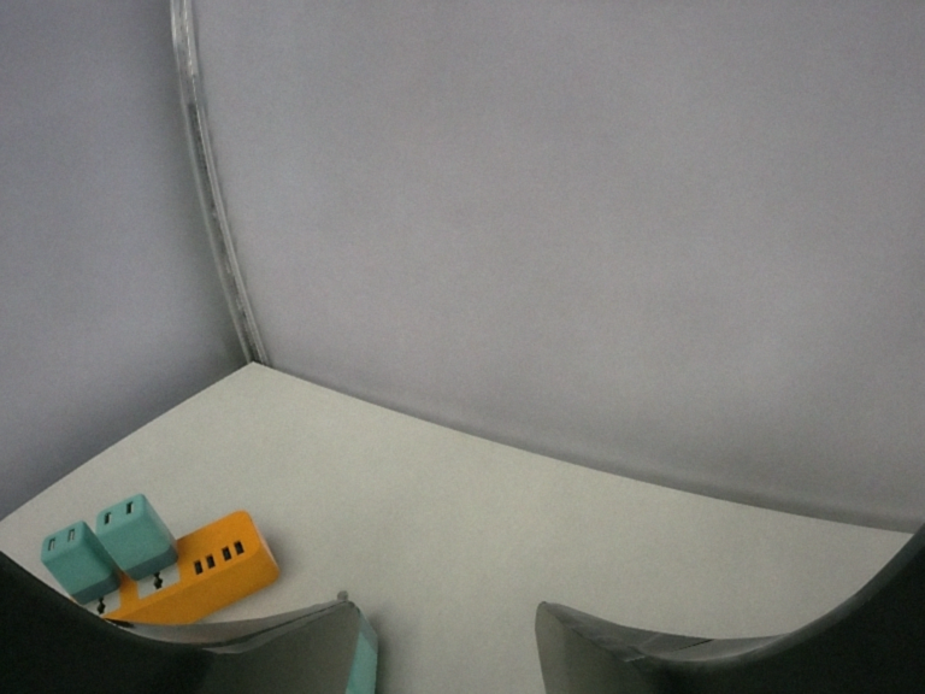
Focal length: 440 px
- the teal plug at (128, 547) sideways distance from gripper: 7.8 inches left
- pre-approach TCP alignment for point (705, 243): 6.0 inches right, 3.2 inches up
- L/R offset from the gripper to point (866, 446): 11.2 inches right
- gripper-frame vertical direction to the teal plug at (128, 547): down
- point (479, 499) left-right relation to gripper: right
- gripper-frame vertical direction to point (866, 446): down
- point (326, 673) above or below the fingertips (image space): below
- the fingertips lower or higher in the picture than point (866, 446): lower
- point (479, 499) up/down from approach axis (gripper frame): 3.9 inches down
